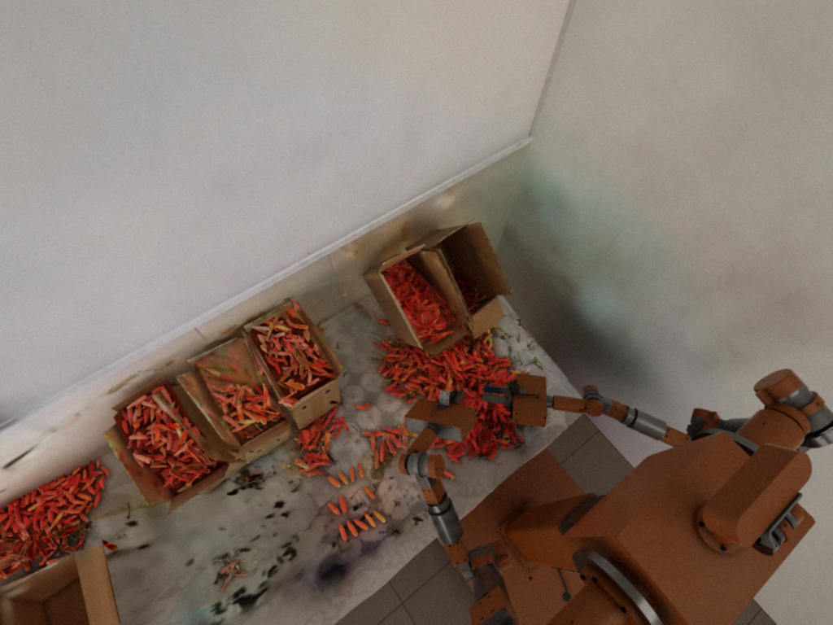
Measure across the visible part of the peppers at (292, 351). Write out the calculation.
Real size ≈ 14.5 cm
Edges: (267, 365), (315, 339)
Size in pixels = sqrt((315 - 267)^2 + (365 - 339)^2) = 55 px
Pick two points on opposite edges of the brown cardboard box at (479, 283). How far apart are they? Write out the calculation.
Real size ≈ 35.5 cm
Edges: (438, 229), (503, 313)
Size in pixels = sqrt((503 - 438)^2 + (313 - 229)^2) = 106 px
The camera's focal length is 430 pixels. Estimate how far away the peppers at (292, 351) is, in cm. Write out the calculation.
Depth = focal length * real size / size in pixels = 430 * 14.5 / 55 = 113.4 cm
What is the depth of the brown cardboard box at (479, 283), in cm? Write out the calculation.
Depth = focal length * real size / size in pixels = 430 * 35.5 / 106 = 144.0 cm
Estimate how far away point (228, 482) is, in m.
1.264
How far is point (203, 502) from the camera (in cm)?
123.8
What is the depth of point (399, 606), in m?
1.751
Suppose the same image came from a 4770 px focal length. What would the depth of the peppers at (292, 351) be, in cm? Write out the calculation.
Depth = focal length * real size / size in pixels = 4770 * 14.5 / 55 = 1257.5 cm
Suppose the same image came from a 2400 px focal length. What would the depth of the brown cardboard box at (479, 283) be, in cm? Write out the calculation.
Depth = focal length * real size / size in pixels = 2400 * 35.5 / 106 = 803.8 cm
